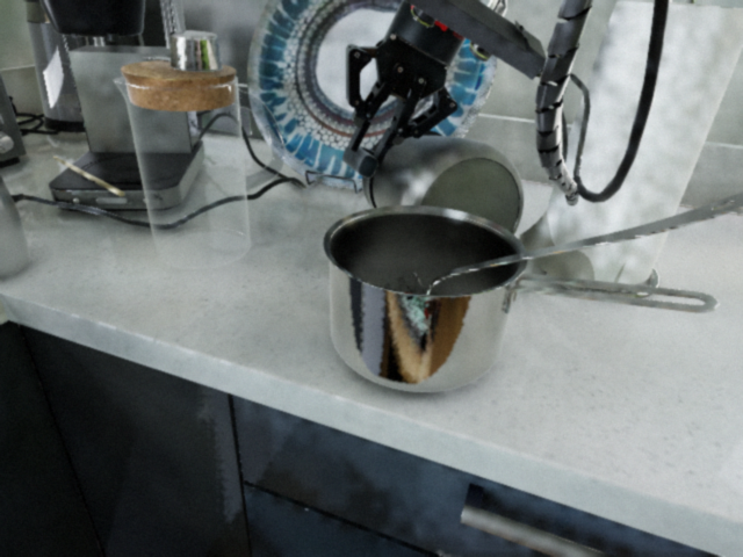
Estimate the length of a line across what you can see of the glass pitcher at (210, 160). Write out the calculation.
True size ≈ 19.7 cm
Edges: (192, 87), (235, 261)
Apparent size = √((235 − 192)² + (261 − 87)²) = 179 px
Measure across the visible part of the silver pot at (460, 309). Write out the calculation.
True size ≈ 28.0 cm
Edges: (329, 298), (716, 298)
Apparent size = 716 − 329 = 387 px
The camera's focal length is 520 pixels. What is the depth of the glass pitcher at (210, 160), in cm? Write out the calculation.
Distance = focal length × true size ÷ apparent size = 520 × 19.7 ÷ 179 = 57.2 cm
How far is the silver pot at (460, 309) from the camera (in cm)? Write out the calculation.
Distance = focal length × true size ÷ apparent size = 520 × 28.0 ÷ 387 = 37.6 cm
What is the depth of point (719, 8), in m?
0.44
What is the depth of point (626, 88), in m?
0.49
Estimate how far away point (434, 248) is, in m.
0.53
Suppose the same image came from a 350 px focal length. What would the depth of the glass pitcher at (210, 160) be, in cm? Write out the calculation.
Distance = focal length × true size ÷ apparent size = 350 × 19.7 ÷ 179 = 38.5 cm
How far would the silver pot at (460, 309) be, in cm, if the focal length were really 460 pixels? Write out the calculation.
Distance = focal length × true size ÷ apparent size = 460 × 28.0 ÷ 387 = 33.3 cm
